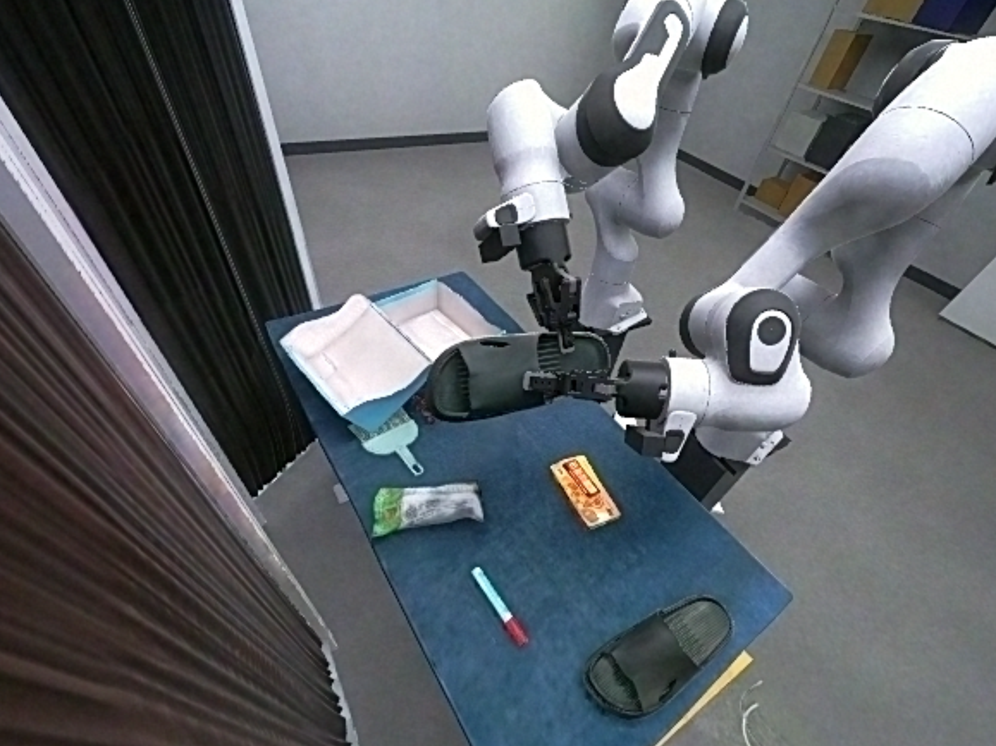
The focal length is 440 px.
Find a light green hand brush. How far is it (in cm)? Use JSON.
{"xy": [370, 444], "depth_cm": 88.4}
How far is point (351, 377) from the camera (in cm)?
97.1
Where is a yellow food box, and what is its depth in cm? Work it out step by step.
Position in the image: (573, 478)
Opposite edges: (565, 459), (604, 524)
Span in the image = √((604 − 565)² + (524 − 459)²) = 76 px
Real span ≈ 15.6 cm
Depth = focal length × real span ÷ span in the image = 440 × 15.6 ÷ 76 = 90.3 cm
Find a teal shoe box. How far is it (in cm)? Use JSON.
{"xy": [381, 339], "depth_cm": 99.8}
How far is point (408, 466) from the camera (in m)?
0.863
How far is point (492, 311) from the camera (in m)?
1.251
